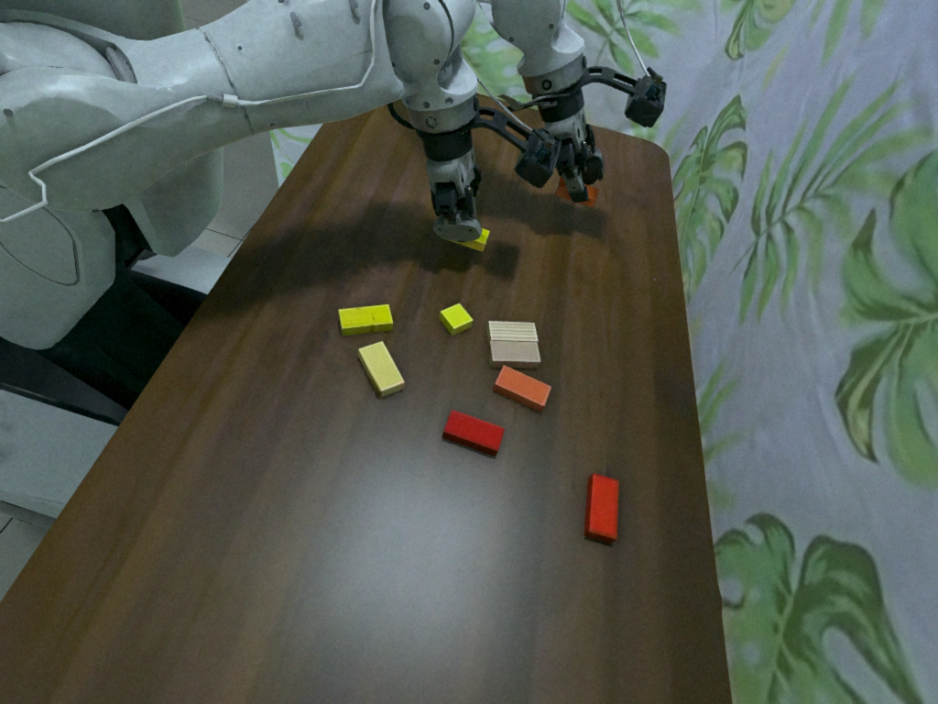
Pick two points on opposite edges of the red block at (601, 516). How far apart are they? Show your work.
Real span ≈ 6.3 cm
Edges: (600, 540), (604, 476)
Span in the image = sqrt((604 - 600)^2 + (540 - 476)^2) = 64 px
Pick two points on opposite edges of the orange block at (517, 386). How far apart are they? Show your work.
Real span ≈ 6.1 cm
Edges: (497, 377), (546, 399)
Span in the image = sqrt((546 - 497)^2 + (399 - 377)^2) = 54 px
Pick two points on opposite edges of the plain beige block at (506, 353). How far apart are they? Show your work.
Real span ≈ 6.1 cm
Edges: (488, 353), (539, 355)
Span in the image = sqrt((539 - 488)^2 + (355 - 353)^2) = 51 px
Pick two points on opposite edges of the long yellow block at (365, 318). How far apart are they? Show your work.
Real span ≈ 6.0 cm
Edges: (339, 322), (391, 316)
Span in the image = sqrt((391 - 339)^2 + (322 - 316)^2) = 52 px
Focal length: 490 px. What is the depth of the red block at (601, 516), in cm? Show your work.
Distance from the camera = focal length * real span / span in the image = 490 * 6.3 / 64 = 48.2 cm
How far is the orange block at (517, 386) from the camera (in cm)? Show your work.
Distance from the camera = focal length * real span / span in the image = 490 * 6.1 / 54 = 55.4 cm
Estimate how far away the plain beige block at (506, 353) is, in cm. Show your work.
Distance from the camera = focal length * real span / span in the image = 490 * 6.1 / 51 = 58.6 cm
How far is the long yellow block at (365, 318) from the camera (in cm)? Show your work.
Distance from the camera = focal length * real span / span in the image = 490 * 6.0 / 52 = 56.5 cm
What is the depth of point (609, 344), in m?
0.64
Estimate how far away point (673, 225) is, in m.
0.81
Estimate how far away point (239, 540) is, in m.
0.43
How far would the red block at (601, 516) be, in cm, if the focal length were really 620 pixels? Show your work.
Distance from the camera = focal length * real span / span in the image = 620 * 6.3 / 64 = 61.0 cm
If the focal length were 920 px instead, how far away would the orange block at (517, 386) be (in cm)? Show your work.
Distance from the camera = focal length * real span / span in the image = 920 * 6.1 / 54 = 103.9 cm
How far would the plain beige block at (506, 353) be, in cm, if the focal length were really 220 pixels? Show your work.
Distance from the camera = focal length * real span / span in the image = 220 * 6.1 / 51 = 26.3 cm
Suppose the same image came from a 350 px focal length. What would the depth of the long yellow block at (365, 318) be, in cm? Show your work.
Distance from the camera = focal length * real span / span in the image = 350 * 6.0 / 52 = 40.4 cm
